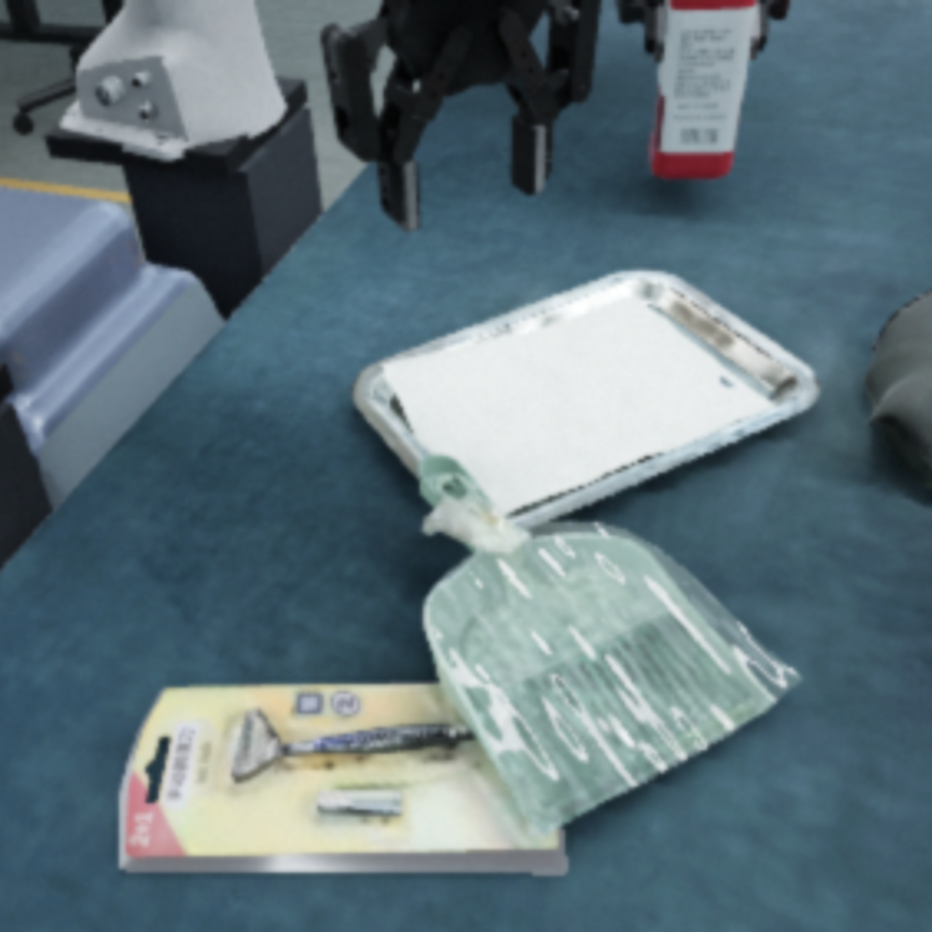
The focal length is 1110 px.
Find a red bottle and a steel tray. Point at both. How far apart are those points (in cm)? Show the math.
Red bottle: at (702, 41), depth ~ 79.1 cm
Steel tray: at (745, 342), depth ~ 73.2 cm
Difference across the image ~ 22.1 cm
Depth difference = 79.1 - 73.2 = 5.9 cm
Total distance = sqrt(difference across the image**2 + depth difference**2) = sqrt(22.1**2 + 5.9**2) = 22.9 cm
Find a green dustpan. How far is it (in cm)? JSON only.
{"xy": [580, 619], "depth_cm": 54.5}
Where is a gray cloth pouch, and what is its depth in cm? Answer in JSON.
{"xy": [930, 351], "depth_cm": 66.3}
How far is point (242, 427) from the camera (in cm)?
74.3
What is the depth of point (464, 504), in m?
0.58
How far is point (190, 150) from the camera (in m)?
1.02
